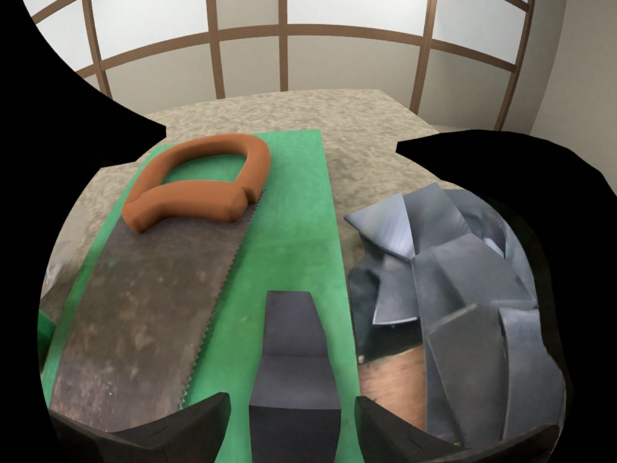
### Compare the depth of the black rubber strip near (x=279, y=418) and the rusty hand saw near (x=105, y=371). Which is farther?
the rusty hand saw

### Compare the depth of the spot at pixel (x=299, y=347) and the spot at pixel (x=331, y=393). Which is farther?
the spot at pixel (x=299, y=347)

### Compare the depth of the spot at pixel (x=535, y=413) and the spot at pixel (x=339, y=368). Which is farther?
the spot at pixel (x=339, y=368)

